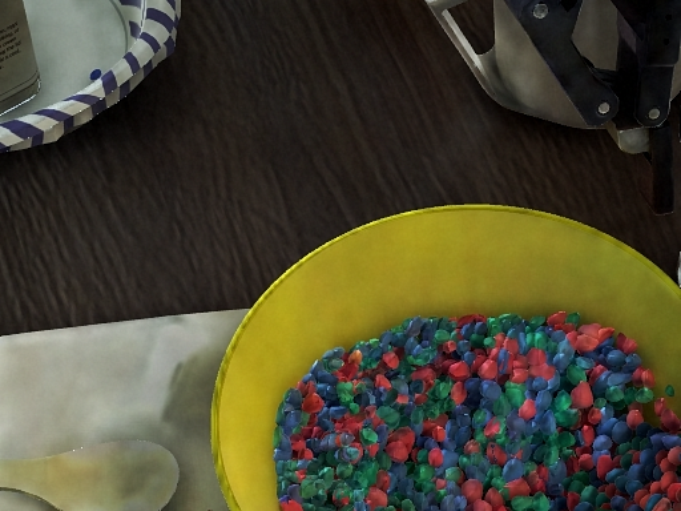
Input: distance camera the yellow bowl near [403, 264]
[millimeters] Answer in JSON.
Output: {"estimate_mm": 971}
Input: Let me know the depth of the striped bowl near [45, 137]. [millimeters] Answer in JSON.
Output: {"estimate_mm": 1037}
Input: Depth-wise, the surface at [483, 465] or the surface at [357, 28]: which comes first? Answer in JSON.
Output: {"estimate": "surface at [483, 465]"}
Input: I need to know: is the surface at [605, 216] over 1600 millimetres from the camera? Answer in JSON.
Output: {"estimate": false}
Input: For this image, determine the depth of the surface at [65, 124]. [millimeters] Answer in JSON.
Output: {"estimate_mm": 1041}
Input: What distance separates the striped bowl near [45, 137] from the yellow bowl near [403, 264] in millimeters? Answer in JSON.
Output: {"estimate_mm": 158}
